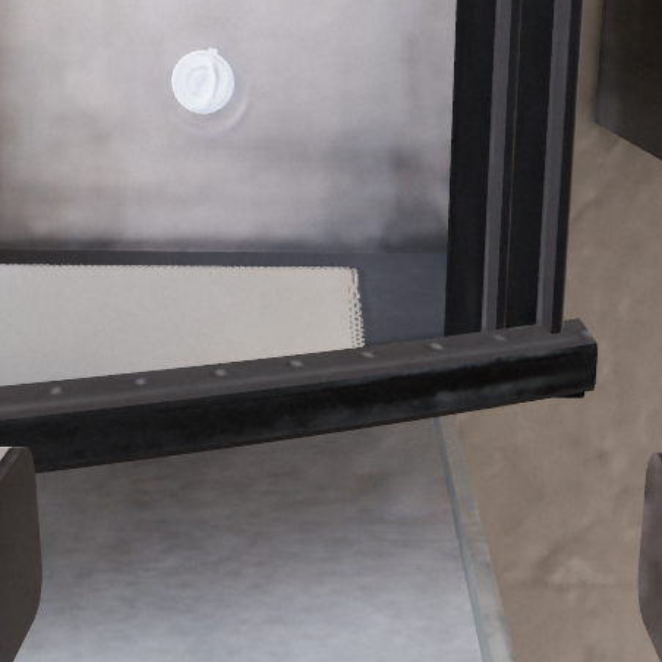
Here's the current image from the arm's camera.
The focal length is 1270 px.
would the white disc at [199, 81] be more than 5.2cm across No.
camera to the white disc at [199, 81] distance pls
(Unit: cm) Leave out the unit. 61.0
